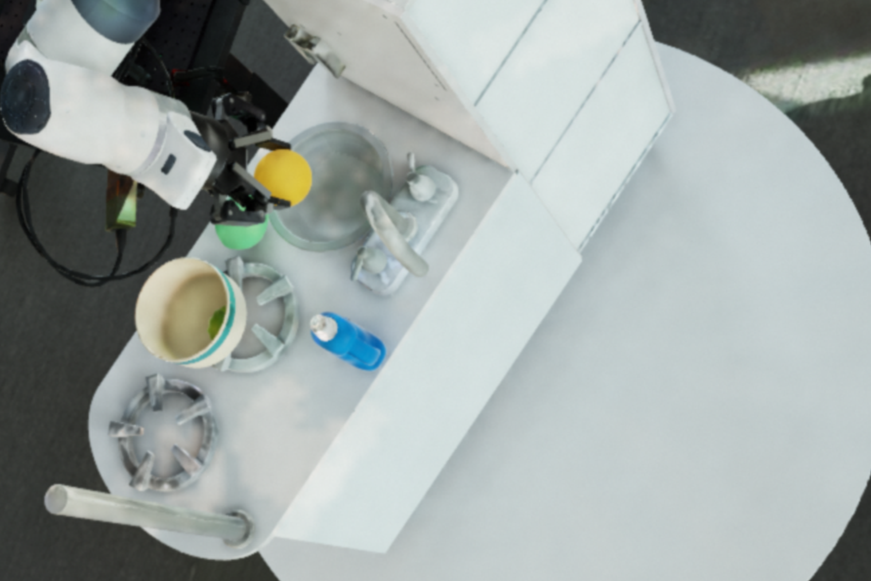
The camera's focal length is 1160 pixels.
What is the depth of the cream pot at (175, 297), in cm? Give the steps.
Real size ≈ 13.3 cm
Opposite edges: (141, 289), (240, 338)
Apparent size = sqrt((240 - 141)^2 + (338 - 289)^2) = 110 px
Depth = focal length * real size / apparent size = 1160 * 13.3 / 110 = 140.3 cm
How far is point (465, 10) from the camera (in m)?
1.064
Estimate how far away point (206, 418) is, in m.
1.357
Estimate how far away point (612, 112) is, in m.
1.464
